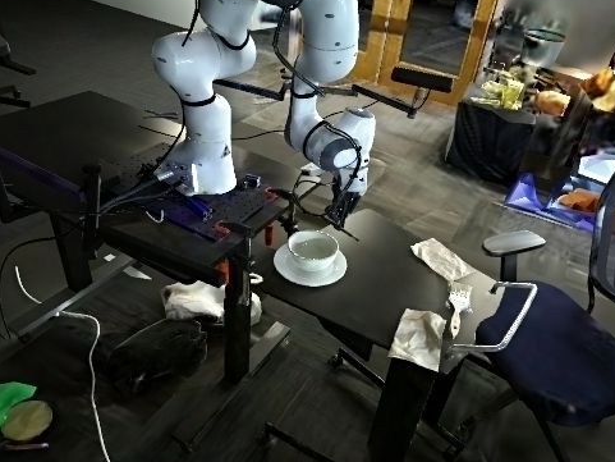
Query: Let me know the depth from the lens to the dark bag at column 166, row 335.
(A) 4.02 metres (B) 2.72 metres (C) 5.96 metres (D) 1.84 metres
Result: D
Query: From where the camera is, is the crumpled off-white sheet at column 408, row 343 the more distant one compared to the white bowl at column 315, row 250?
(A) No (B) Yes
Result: A
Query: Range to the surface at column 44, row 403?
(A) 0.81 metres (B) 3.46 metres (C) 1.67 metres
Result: C
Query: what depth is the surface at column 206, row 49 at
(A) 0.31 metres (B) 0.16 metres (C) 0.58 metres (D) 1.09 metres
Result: D
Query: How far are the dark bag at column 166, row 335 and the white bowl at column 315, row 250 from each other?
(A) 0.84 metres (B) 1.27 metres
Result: A
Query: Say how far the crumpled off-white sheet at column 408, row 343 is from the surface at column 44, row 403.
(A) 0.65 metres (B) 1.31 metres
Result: B
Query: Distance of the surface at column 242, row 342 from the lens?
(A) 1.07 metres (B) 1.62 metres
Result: B
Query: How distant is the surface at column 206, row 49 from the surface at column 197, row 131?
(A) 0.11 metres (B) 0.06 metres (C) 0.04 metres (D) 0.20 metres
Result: D
